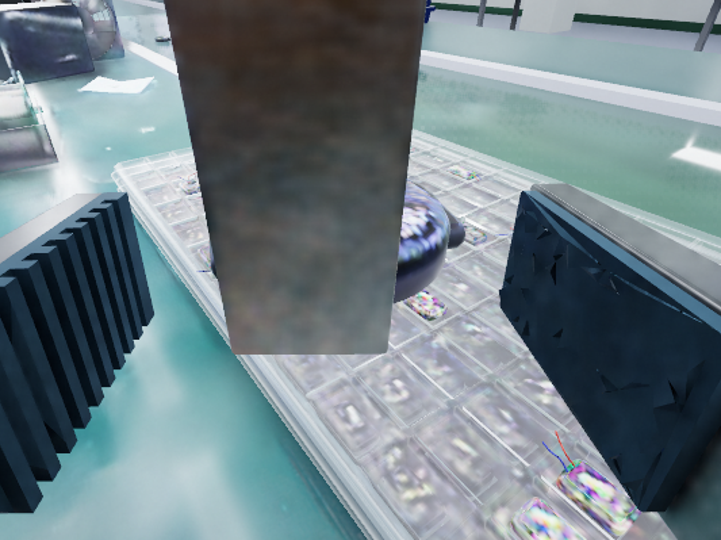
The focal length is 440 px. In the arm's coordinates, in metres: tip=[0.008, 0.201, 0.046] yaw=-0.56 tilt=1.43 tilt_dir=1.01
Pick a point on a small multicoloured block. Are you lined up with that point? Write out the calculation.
Small multicoloured block: pixel (618, 506)
Going straight down, the gripper lands at: (320, 284)
Offset right in the picture ≈ 0.097 m
Offset up in the picture ≈ 0.009 m, after correcting for the viewing angle (in raw pixels, the point is below the landing spot)
Picture right, in the arm's axes = (cos(yaw), sin(yaw)) = (cos(-0.56), sin(-0.56)) = (0.847, -0.531)
Picture up, in the arm's axes = (-sin(yaw), cos(yaw)) = (0.531, 0.847)
Move = offset right × picture right + offset up × picture up = 0.097 × (0.847, -0.531) + 0.009 × (0.531, 0.847) = (0.087, -0.044) m
Target = tip + move = (0.008, 0.201) + (0.087, -0.044) = (0.095, 0.157) m
Distance to move = √(0.087² + (-0.044)²) = 0.097 m
Lined up (within 0.02 m)? 0.097 ≥ 0.02, so no
